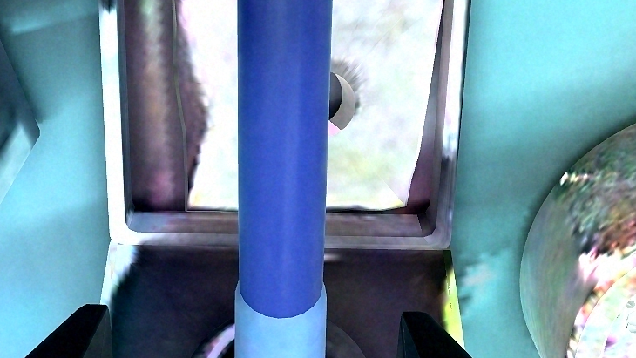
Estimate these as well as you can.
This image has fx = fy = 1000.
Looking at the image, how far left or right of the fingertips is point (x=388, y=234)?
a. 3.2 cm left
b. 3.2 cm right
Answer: b. 3.2 cm right
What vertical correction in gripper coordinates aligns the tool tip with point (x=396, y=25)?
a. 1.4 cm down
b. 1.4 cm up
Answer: a. 1.4 cm down
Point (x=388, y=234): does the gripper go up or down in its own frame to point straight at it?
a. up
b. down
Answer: b. down
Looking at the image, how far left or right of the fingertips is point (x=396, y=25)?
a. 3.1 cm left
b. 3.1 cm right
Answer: b. 3.1 cm right
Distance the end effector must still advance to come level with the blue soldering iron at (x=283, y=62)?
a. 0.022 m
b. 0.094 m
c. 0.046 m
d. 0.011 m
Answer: c. 0.046 m
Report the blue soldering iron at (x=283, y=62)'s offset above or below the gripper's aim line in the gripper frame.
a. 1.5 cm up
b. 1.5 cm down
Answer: a. 1.5 cm up
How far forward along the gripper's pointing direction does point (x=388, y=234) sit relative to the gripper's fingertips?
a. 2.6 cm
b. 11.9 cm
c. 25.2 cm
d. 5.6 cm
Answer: b. 11.9 cm
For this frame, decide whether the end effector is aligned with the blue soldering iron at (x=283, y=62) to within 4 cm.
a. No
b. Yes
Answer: b. Yes
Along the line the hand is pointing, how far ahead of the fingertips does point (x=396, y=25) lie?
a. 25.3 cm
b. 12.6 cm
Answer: b. 12.6 cm
